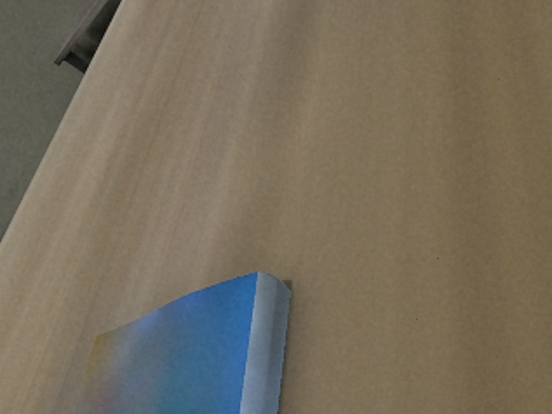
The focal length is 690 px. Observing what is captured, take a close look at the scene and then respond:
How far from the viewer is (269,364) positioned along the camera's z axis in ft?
0.50

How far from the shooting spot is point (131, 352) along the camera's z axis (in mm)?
205

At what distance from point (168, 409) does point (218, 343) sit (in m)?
0.02

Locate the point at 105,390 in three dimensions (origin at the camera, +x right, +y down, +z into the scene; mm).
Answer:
(-51, 55, 204)

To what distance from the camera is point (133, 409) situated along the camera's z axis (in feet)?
0.60

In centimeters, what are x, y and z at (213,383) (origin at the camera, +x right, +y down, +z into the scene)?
(-1.5, 4.0, 15.8)

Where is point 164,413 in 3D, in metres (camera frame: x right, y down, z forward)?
(-0.028, 0.051, 0.170)

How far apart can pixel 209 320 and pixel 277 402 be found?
0.102ft

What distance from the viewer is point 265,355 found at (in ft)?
0.50

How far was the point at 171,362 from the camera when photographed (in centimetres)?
18.0

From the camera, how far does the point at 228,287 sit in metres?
0.17

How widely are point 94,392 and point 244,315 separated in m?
0.07

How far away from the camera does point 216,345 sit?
0.17m

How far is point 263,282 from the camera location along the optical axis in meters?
0.17

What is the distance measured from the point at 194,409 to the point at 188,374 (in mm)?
12

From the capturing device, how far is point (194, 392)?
0.16 meters
